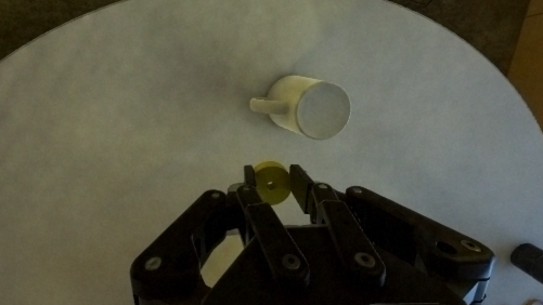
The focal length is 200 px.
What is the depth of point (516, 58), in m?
1.10
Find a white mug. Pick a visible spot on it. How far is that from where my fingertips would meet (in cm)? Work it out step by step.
Where the fingertips would meet: pixel (271, 176), depth ≈ 17.0 cm
White mug: pixel (307, 104), depth ≈ 21.5 cm
Forward = object depth − fingertip depth = 21.5 − 17.0 = 4.5 cm
Right of the fingertips ≈ 4.4 cm
Down from the fingertips ≈ -6.4 cm
Total distance = √(forward² + right² + down²) = √(4.5² + 4.4² + (-6.4)²) = 9.0 cm
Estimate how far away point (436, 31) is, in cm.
31.7
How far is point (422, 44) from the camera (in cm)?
31.9
